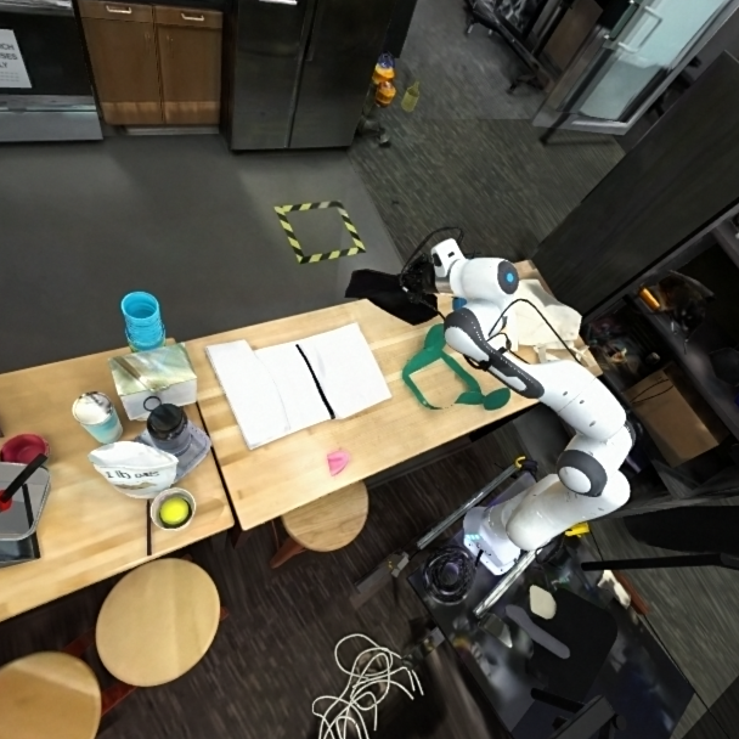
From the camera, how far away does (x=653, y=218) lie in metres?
1.782

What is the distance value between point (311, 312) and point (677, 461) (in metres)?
1.800

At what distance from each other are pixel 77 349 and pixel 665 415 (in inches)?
112.07

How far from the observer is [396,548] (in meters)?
2.332

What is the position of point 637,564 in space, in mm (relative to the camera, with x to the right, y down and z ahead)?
(819, 596, 1360)

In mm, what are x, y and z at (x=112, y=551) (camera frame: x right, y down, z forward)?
(-637, 450, 1117)

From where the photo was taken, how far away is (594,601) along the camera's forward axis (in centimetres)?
153.8

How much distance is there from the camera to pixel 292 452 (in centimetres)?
135.1

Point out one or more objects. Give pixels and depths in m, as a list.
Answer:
- tumbler [92,416]: 1.064 m
- stool [147,636]: 1.300 m
- folded white cloth [314,377]: 1.449 m

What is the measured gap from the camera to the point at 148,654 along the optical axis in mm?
1283

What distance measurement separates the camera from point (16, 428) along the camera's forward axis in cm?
116.9

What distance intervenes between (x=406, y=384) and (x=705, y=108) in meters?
1.370

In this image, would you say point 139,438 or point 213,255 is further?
point 213,255

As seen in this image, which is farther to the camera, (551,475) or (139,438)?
(551,475)

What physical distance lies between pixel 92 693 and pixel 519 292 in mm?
1900

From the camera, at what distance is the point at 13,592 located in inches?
40.54

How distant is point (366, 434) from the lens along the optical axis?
4.743 ft
